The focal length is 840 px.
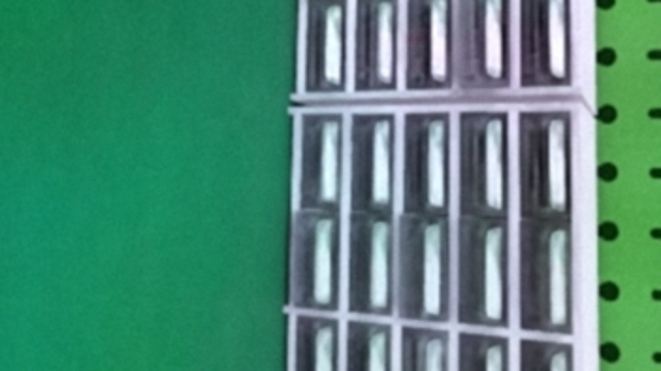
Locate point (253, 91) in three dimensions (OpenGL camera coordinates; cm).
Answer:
(-5.8, 7.1, -62.7)

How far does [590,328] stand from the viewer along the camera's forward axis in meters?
0.675

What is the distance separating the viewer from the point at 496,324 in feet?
2.068

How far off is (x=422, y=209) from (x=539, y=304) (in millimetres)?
103

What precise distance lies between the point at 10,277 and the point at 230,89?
0.248 meters

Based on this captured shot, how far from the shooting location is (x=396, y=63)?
666 millimetres

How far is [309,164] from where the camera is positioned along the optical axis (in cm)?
68.4

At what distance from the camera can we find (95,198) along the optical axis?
0.444 m

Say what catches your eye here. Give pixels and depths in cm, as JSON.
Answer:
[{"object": "white drawer cabinet", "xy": [498, 255], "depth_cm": 62.8}]

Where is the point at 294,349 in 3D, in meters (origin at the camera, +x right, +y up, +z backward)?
(-0.030, -0.129, -0.686)

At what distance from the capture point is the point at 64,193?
16.52 inches

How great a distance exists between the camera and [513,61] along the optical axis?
635mm

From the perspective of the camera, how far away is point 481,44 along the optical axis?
2.079 feet

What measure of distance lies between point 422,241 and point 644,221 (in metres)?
0.220
